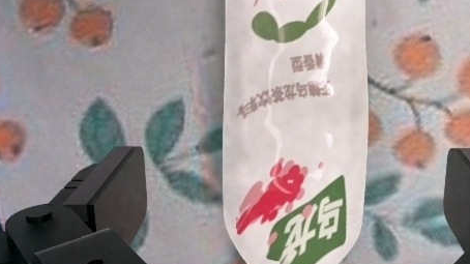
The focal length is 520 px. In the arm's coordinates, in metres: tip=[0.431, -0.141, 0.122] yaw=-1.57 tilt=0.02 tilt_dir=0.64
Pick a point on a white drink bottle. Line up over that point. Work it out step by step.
White drink bottle: at (307, 30)
Spot straight below the gripper: (296, 129)
Gap right in the picture ≈ 0.004 m
Gap up in the picture ≈ 0.036 m
Picture right, in the arm's axes = (cos(yaw), sin(yaw)) = (cos(-1.57), sin(-1.57)) = (0.001, -1.000)
Picture up, in the arm's axes = (-sin(yaw), cos(yaw)) = (1.000, 0.001)
Move = gap right × picture right + gap up × picture up = 0.004 × (0.001, -1.000) + 0.036 × (1.000, 0.001) = (0.036, -0.004) m
Goal = tip + move = (0.431, -0.141) + (0.036, -0.004) = (0.467, -0.145) m
Length of the move = √(0.036² + (-0.004)²) = 0.036 m
Already lined up (within 0.02 m)? 0.036 ≥ 0.02, so no
